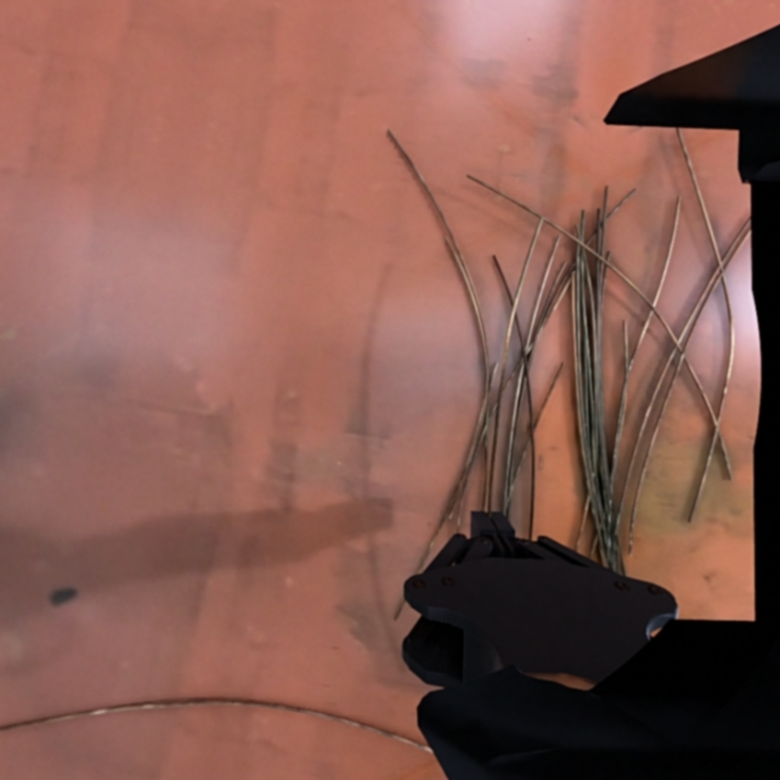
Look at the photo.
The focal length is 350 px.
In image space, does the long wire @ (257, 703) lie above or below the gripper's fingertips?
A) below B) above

A)

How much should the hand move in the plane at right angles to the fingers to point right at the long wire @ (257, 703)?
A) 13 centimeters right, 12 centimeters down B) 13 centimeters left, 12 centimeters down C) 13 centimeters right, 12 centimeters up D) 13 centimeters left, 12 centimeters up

B)

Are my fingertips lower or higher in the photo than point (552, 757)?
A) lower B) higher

B)

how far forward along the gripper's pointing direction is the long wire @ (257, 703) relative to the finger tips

3 centimeters

